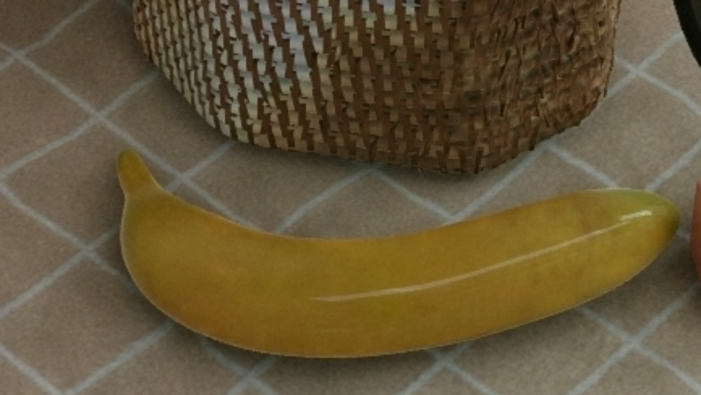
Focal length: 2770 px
From where this photo was taken, how far away is the yellow banana at (233, 301)?

86.8 centimetres.

I need to know if the brown woven basket at (523, 5) is closer than 220 centimetres to the camera. Yes or no?

Yes.

For this image, determine the depth of point (400, 80).

90.5 centimetres.

distance camera point (572, 15)

90.8 centimetres.

